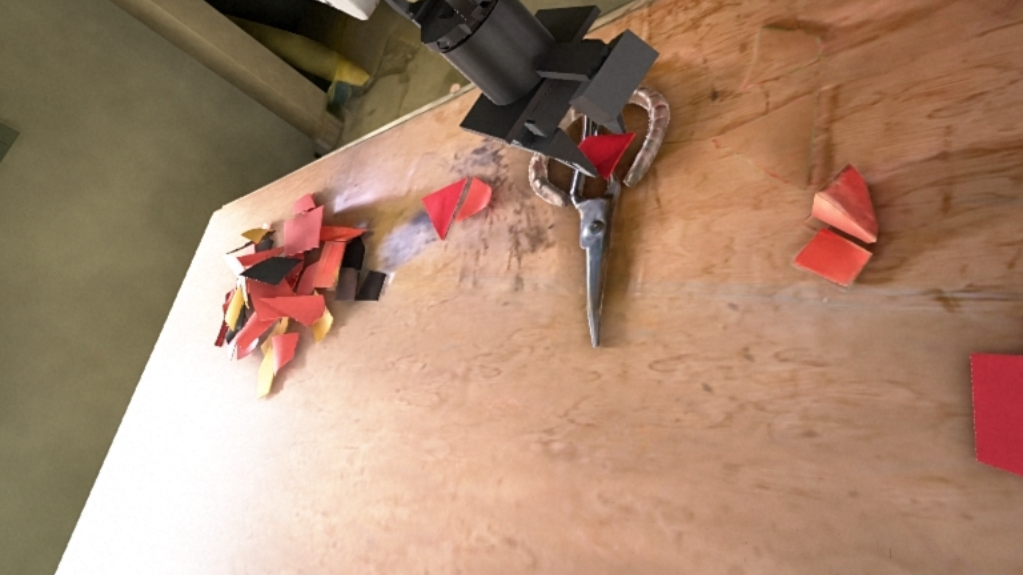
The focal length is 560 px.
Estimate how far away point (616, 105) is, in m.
0.297
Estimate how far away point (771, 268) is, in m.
0.345
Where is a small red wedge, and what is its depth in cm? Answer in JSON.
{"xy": [846, 200], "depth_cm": 31.8}
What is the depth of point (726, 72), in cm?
43.5
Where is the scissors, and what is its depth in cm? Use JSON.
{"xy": [594, 221], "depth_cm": 43.9}
